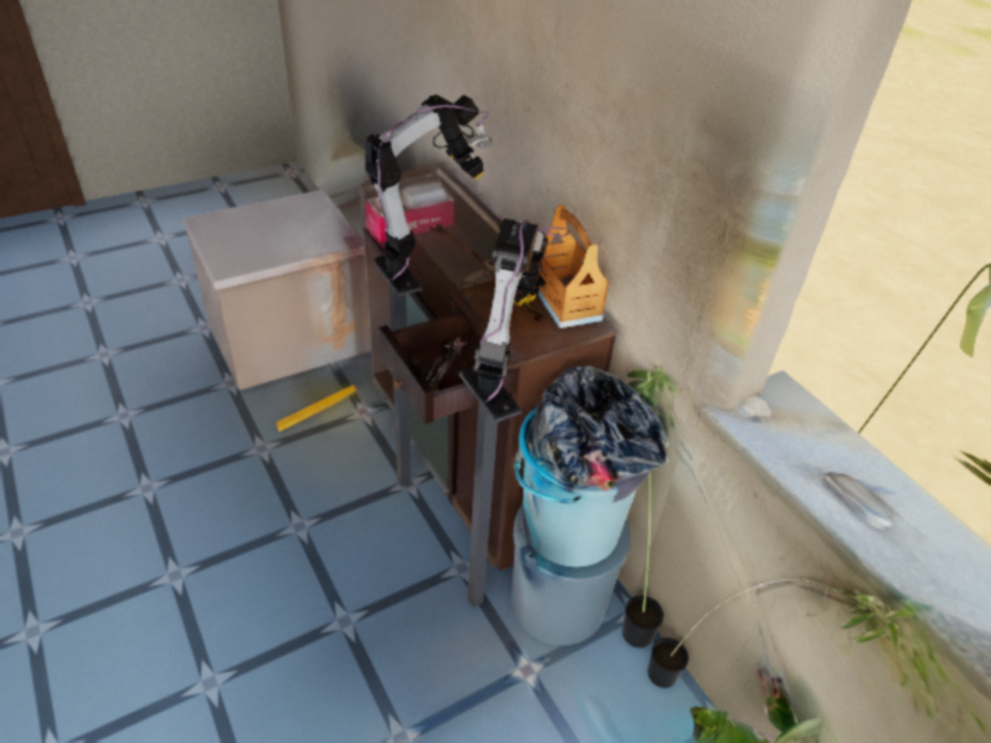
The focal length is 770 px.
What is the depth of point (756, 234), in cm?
180.4
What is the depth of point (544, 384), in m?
2.330
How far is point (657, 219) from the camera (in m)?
2.090
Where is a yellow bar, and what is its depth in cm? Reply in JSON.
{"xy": [344, 395], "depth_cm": 352.1}
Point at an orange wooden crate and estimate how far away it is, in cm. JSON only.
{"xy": [556, 305], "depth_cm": 231.8}
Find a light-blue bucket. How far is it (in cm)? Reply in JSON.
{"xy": [559, 517], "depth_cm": 224.5}
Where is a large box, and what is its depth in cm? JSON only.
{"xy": [265, 276], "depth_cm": 322.8}
